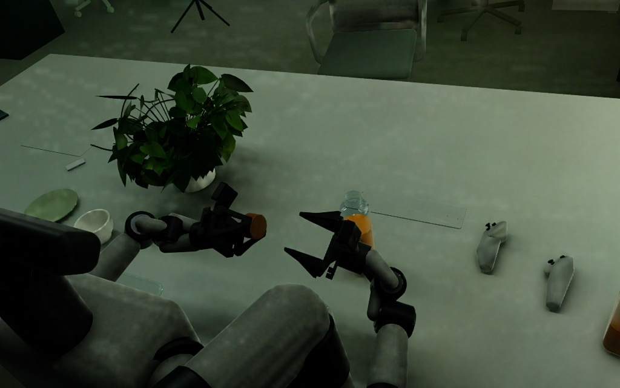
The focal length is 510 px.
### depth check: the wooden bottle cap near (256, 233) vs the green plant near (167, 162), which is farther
the green plant

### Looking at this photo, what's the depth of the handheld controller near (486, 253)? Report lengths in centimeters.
108.8 cm

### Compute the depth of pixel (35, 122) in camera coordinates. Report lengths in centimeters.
192.7 cm

